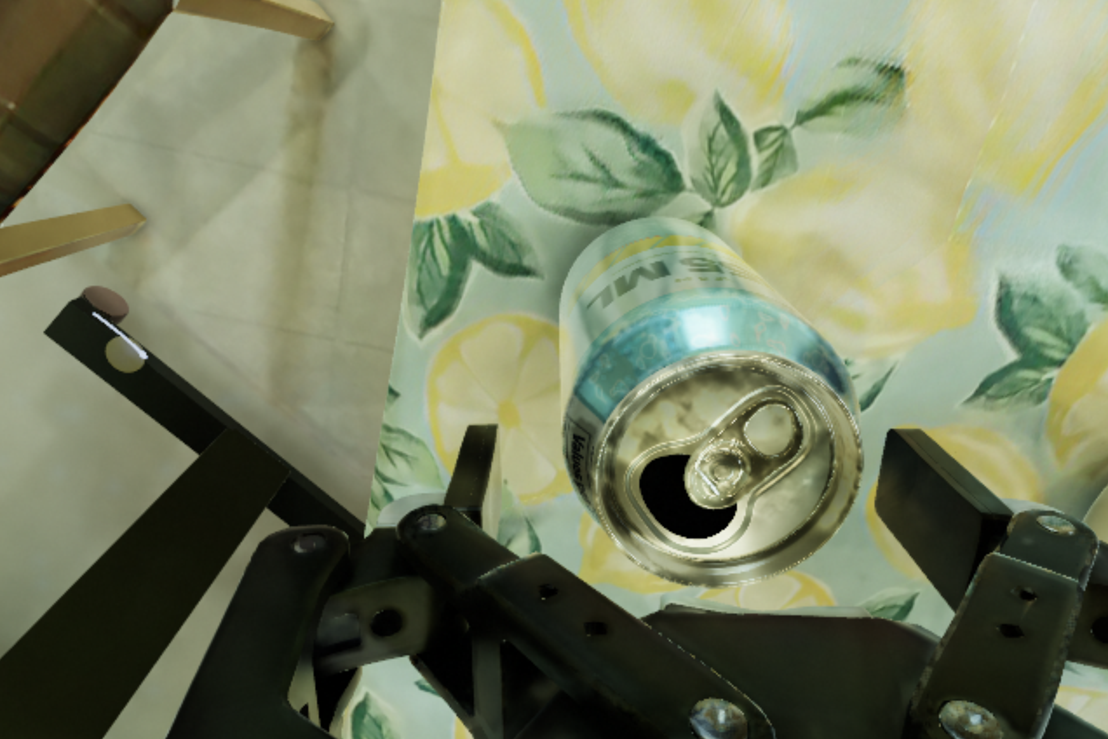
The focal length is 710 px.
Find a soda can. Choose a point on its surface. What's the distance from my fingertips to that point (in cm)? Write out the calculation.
Where the fingertips would meet: at (679, 440), depth ≈ 17.1 cm
Soda can: at (702, 379), depth ≈ 13.9 cm
Ahead = object depth − fingertip depth = 13.9 − 17.1 = -3.2 cm
Right of the fingertips ≈ -0.1 cm
Down from the fingertips ≈ -1.5 cm
Distance = √(ahead² + right² + down²) = √((-3.2)² + (-0.1)² + (-1.5)²) = 3.5 cm
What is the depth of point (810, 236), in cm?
24.5
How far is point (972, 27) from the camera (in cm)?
21.9
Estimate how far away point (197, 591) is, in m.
0.787
